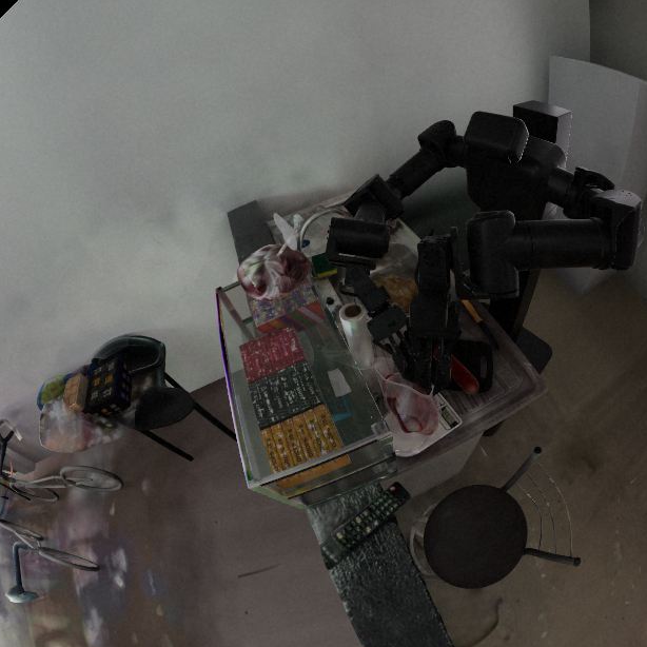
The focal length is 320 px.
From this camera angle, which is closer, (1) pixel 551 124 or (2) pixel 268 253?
(2) pixel 268 253

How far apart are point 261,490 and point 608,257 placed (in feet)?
1.995

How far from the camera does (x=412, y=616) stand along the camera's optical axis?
15.02 inches

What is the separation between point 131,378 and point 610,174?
312.4 centimetres

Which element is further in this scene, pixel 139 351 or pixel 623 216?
pixel 139 351

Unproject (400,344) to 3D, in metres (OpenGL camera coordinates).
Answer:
(0.235, -0.062, -0.949)

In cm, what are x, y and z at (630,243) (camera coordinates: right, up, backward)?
(48.8, 13.5, -33.0)

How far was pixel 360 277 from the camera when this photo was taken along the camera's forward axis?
0.607m

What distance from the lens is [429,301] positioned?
0.395m

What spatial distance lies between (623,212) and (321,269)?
40.19 inches

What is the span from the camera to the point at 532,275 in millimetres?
1090

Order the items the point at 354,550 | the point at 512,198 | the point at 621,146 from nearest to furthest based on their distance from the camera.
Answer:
the point at 354,550, the point at 512,198, the point at 621,146

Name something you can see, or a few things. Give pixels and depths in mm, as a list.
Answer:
- dark stool [477,524]: 744 mm
- black remote control [372,521]: 509 mm
- glass display case [279,358]: 516 mm

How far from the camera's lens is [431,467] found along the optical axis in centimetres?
105.7

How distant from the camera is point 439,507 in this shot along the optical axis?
2.657 feet

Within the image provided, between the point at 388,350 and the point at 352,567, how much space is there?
43.9 cm

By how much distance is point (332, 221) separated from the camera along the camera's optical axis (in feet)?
2.086

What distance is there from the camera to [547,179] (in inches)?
23.45
